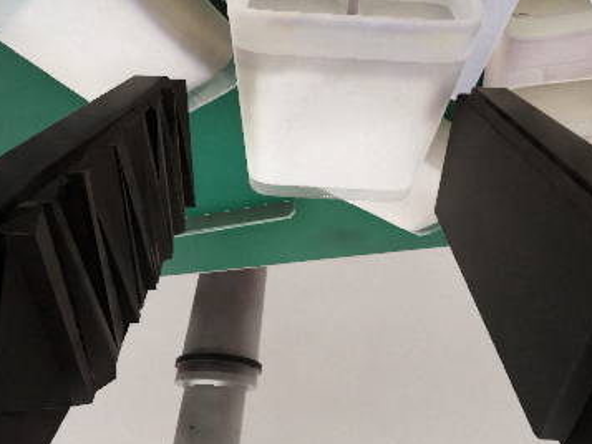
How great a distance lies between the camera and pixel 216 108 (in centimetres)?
12.3

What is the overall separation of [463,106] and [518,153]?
0.021 m

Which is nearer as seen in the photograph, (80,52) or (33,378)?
(33,378)

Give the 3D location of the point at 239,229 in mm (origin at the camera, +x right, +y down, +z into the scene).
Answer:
(-26, -1, 195)

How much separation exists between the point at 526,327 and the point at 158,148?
0.056 meters

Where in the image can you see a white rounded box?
(337,43)

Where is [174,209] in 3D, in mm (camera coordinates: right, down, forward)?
(-22, -4, 77)

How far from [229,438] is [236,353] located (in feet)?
0.363

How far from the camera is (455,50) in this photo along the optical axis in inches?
2.33

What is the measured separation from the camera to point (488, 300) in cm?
6.1

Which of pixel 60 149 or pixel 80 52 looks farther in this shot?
pixel 80 52

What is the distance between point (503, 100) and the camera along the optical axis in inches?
2.52

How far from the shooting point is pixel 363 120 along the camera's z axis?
74 millimetres

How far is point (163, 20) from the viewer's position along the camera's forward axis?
77mm

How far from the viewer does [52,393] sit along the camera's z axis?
4.8 cm

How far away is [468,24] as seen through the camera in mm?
55
